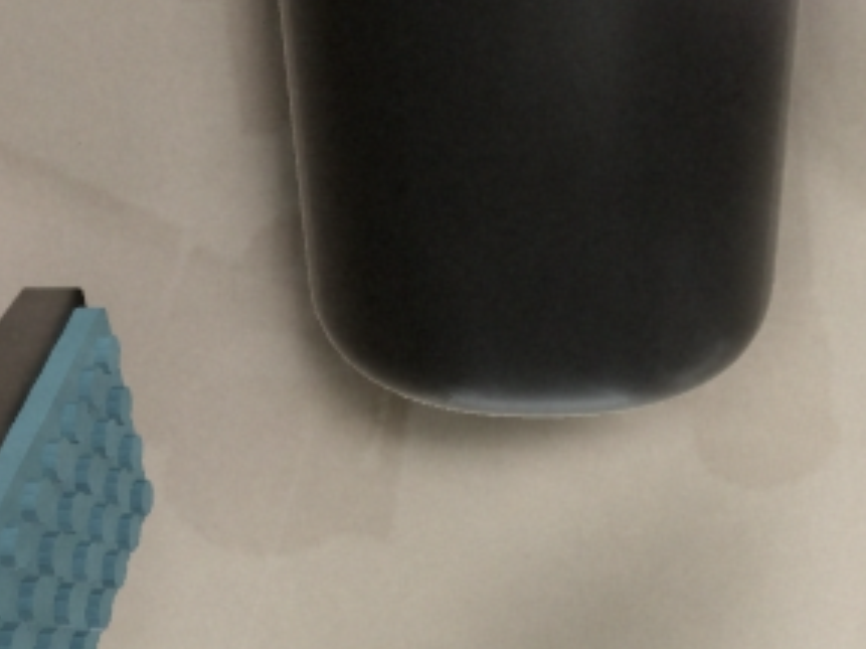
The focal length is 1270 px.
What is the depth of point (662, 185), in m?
0.116
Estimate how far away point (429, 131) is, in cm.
11.3
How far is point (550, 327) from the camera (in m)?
0.125
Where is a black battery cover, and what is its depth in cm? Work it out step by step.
Location: (598, 92)
Opposite edges: (284, 49), (796, 49)
Size in pixels = 796 - 284 = 512 px
Physical size ~ 4.8 cm
Depth = focal length * physical size / size in pixels = 1270 * 4.8 / 512 = 11.9 cm
